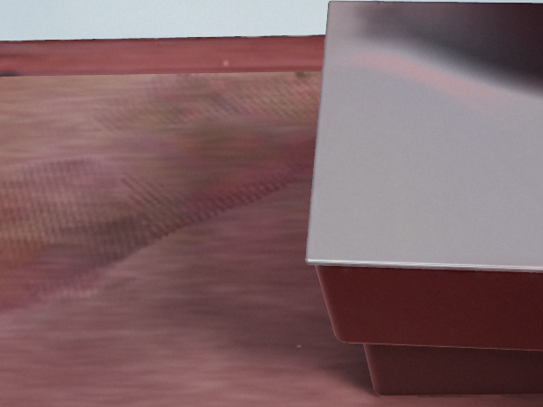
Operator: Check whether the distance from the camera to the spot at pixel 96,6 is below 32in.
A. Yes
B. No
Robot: B
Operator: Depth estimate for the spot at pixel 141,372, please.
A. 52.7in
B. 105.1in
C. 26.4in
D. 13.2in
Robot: C
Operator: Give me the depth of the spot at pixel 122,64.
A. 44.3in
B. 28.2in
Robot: B
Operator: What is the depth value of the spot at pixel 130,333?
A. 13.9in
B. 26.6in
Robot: B
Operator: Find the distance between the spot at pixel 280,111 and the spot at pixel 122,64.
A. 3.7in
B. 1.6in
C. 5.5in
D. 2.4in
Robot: D
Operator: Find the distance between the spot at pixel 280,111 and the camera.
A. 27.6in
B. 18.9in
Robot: A
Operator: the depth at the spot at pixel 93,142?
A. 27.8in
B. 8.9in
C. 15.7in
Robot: A
